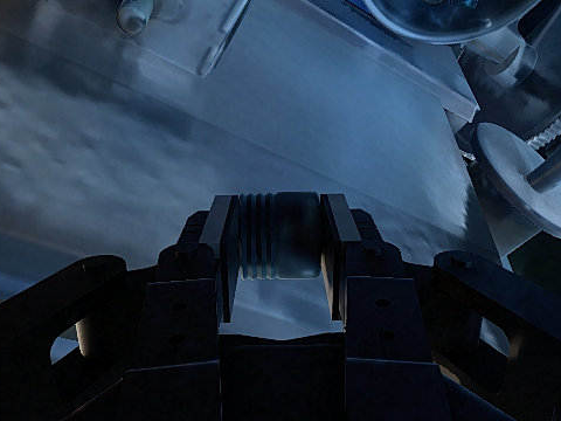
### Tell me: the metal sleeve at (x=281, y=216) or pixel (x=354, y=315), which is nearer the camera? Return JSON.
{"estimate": "pixel (x=354, y=315)"}

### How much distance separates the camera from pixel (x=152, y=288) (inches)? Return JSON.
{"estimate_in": 3.6}

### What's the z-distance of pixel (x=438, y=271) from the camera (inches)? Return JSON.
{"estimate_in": 4.2}

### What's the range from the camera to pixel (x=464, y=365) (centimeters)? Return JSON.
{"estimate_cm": 10.8}

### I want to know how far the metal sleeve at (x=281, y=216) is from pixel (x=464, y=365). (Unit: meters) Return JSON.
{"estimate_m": 0.069}

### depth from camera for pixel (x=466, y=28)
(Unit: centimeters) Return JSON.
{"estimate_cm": 49.3}

